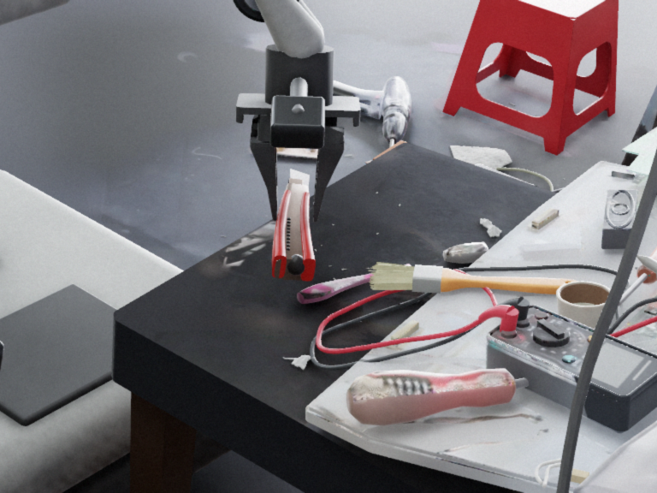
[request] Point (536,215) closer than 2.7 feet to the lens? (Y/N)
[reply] N.
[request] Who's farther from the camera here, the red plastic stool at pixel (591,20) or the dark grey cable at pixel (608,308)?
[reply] The red plastic stool is the farther one.
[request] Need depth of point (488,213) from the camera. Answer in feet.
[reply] The camera is 5.1 feet from point (488,213).
